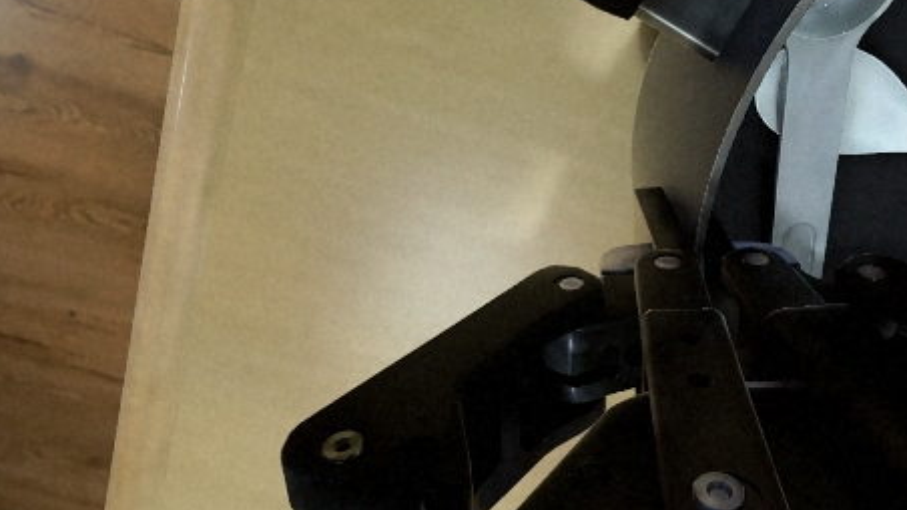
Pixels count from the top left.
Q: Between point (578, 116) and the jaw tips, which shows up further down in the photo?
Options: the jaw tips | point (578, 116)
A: the jaw tips
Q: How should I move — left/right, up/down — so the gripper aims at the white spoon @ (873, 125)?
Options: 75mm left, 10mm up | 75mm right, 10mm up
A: 75mm right, 10mm up
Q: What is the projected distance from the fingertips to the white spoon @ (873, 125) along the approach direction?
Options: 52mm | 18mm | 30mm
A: 52mm
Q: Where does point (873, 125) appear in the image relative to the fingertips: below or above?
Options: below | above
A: above
